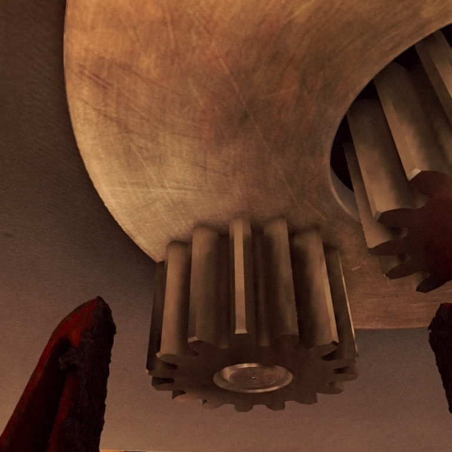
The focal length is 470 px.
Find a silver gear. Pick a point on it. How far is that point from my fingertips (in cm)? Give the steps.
Where the fingertips would meet: at (274, 322), depth ≈ 9.7 cm
Silver gear: at (217, 276), depth ≈ 9.1 cm
Ahead = object depth - fingertip depth = 9.1 - 9.7 = -0.6 cm
Right of the fingertips ≈ -1.2 cm
Down from the fingertips ≈ -1.0 cm
Straight-line distance = √(ahead² + right² + down²) = √((-0.6)² + (-1.2)² + (-1.0)²) = 1.7 cm
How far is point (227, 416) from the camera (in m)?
0.22
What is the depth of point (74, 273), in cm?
12.4
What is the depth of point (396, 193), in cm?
6.7
